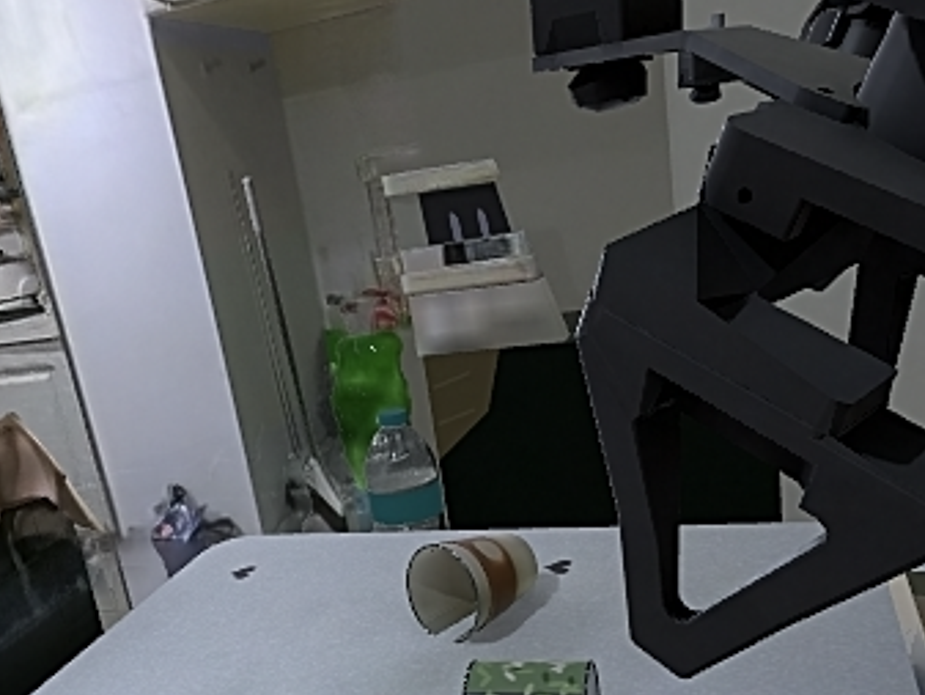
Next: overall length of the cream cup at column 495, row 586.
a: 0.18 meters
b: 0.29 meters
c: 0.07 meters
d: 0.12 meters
d
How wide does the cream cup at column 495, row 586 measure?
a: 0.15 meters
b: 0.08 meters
b
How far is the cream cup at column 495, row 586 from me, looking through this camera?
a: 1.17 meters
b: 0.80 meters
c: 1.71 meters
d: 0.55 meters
b
